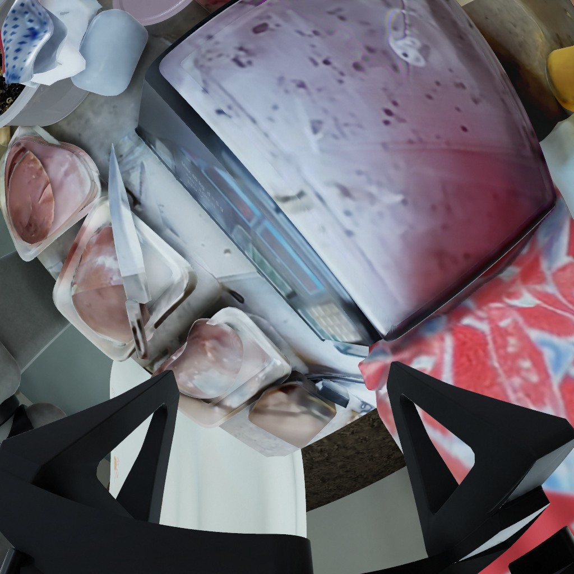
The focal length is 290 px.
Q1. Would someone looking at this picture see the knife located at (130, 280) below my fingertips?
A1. no

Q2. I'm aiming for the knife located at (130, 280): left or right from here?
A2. left

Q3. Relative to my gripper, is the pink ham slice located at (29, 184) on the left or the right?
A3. left

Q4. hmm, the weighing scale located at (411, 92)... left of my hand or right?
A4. right

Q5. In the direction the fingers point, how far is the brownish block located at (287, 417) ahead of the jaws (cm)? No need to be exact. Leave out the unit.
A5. 20

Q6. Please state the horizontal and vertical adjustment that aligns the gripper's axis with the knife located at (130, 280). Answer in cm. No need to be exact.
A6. left 17, then down 3

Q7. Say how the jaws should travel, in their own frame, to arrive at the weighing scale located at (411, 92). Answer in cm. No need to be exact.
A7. right 9, then up 14, then forward 11

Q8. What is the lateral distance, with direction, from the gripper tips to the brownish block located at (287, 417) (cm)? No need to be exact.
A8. right 1

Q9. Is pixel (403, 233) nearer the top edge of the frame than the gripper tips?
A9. yes

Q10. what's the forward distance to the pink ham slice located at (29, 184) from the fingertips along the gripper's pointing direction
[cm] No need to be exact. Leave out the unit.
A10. 19

